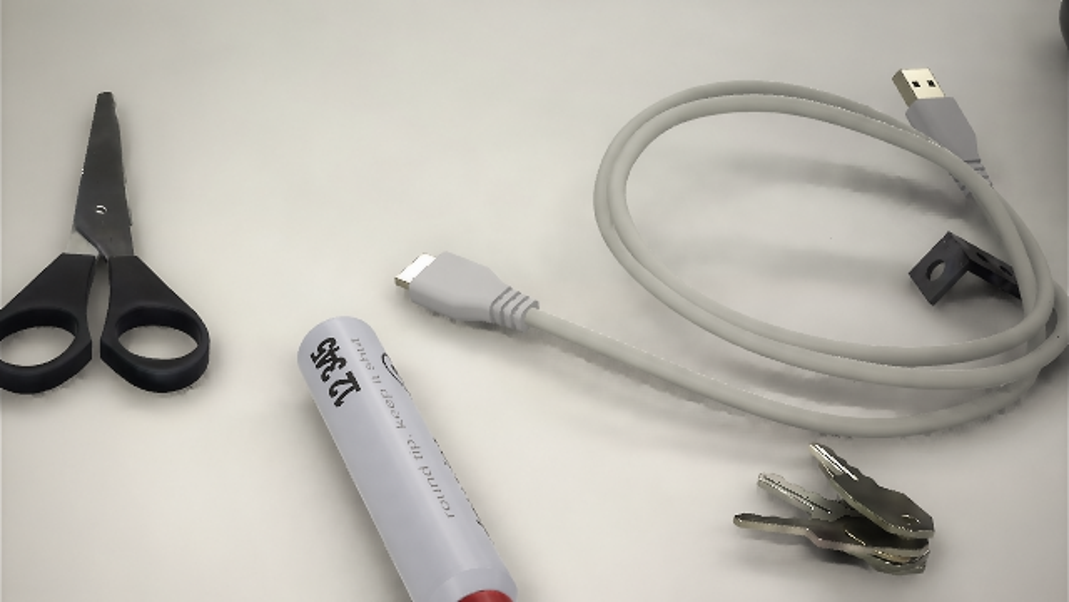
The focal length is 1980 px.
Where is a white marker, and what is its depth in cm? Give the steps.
Location: (440, 552)
Edge pixels: (360, 494), (440, 450)
Size in pixels = √((440 − 360)² + (494 − 450)²) = 91 px
True size ≈ 1.8 cm
Distance = focal length × true size ÷ size in pixels = 1980 × 1.8 ÷ 91 = 39.2 cm
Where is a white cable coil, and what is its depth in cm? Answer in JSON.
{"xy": [934, 112], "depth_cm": 56.3}
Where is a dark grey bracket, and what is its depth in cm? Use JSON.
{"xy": [919, 271], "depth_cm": 51.6}
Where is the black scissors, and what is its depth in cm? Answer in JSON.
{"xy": [131, 278], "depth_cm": 47.1}
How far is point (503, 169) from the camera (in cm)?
55.2
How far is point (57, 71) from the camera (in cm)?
57.9
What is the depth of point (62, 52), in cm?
59.0
